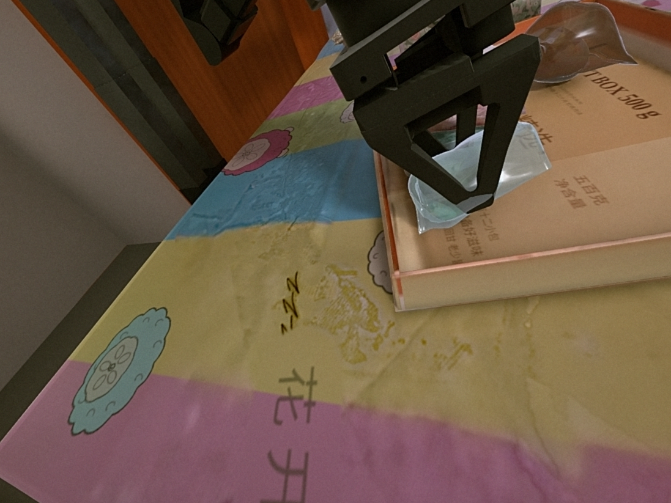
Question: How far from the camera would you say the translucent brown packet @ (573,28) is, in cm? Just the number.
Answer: 22

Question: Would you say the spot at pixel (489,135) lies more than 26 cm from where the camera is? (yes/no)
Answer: no

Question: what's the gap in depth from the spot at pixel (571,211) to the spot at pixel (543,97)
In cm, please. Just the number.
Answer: 8

